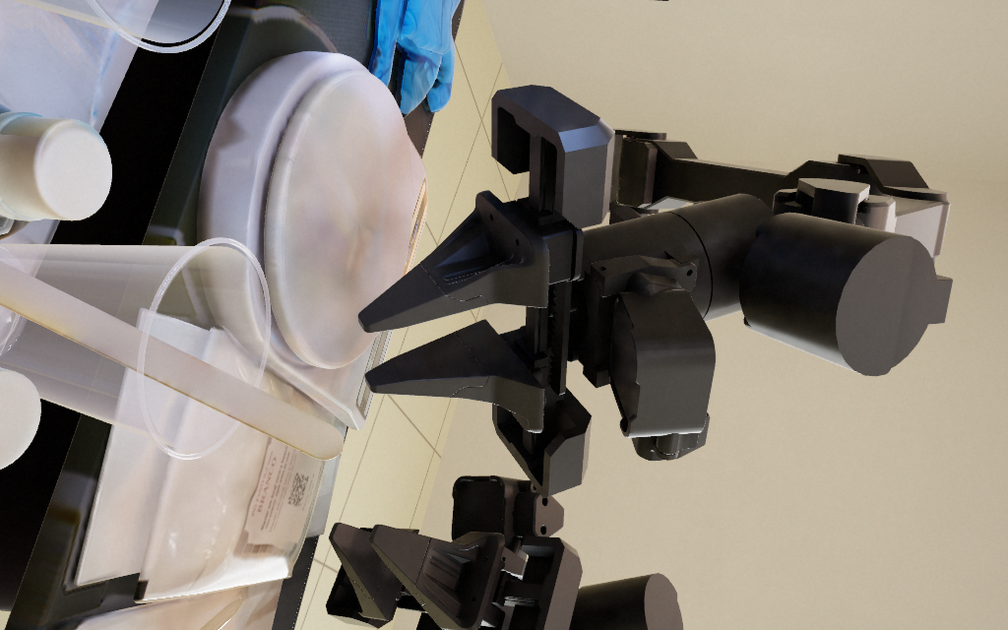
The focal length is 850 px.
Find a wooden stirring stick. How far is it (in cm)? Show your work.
Pixel: (225, 400)
Edges: (233, 418), (249, 384)
Size in pixels = sqrt((249 - 233)^2 + (418 - 384)^2) = 38 px
Actual size ≈ 1.4 cm
Distance from the camera = focal length * actual size / size in pixels = 850 * 1.4 / 38 = 31.3 cm
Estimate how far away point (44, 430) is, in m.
0.423
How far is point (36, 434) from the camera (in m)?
0.421
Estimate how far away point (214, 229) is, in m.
0.358
